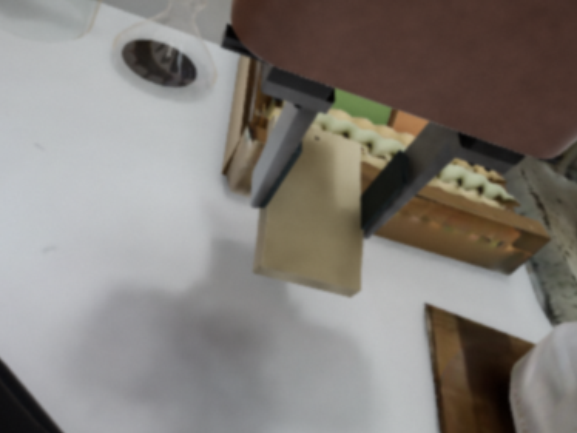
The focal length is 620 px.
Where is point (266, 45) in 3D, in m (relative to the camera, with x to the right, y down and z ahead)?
(-0.007, -0.056, 0.205)

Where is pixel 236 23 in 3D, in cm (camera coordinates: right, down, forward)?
(-1.7, -6.4, 20.9)

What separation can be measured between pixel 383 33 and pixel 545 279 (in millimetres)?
335

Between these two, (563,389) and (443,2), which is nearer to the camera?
(443,2)

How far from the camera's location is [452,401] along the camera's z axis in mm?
353

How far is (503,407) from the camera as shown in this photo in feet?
1.200

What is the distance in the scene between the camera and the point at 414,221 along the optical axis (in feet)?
1.399

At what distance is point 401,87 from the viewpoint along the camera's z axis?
0.216m

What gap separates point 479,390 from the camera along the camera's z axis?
0.367m

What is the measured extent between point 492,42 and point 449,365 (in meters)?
0.227

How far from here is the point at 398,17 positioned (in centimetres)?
19.4

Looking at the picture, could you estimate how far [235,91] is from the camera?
484 millimetres

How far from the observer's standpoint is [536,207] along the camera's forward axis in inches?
20.65

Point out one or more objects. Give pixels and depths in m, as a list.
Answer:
- black power cable (11, 429): 0.101 m
- cream slab (329, 184): 0.311 m
- glass candle holder (144, 60): 0.438 m
- wooden tray (497, 244): 0.444 m

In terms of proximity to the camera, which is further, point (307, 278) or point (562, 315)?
point (562, 315)

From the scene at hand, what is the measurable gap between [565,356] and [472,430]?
6.5 cm

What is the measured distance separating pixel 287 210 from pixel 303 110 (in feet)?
0.210

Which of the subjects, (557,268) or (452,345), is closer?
(452,345)
